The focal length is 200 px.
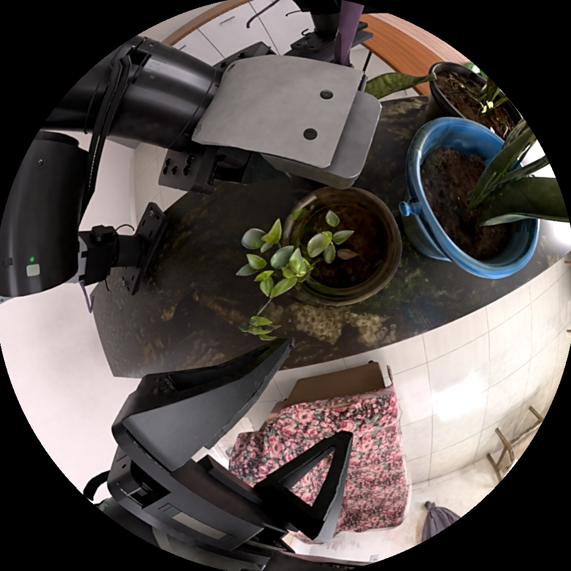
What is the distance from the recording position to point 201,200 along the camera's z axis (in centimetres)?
30.4

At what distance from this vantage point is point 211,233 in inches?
11.89

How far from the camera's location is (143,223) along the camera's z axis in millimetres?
315

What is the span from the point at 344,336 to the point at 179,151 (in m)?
0.26

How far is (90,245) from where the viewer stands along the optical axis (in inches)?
7.36

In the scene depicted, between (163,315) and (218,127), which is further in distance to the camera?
(163,315)

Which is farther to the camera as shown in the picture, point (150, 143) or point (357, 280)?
point (357, 280)

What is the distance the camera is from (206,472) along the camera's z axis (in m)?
0.07

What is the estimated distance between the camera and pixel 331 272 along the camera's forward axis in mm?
215

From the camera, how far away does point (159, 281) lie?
1.161ft

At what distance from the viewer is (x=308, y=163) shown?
59 millimetres

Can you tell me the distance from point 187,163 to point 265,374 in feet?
0.35

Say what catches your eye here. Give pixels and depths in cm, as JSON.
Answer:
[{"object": "blue plant pot", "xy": [495, 228], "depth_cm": 10.6}, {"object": "small brown plant pot", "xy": [325, 250], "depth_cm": 17.3}]

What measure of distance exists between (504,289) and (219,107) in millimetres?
375

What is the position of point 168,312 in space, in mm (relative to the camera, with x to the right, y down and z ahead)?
(-235, 54, 353)

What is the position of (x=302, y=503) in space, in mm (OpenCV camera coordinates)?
(10, 126, 66)

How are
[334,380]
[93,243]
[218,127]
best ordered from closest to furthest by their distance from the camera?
1. [218,127]
2. [93,243]
3. [334,380]

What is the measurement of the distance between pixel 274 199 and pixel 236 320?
0.620ft
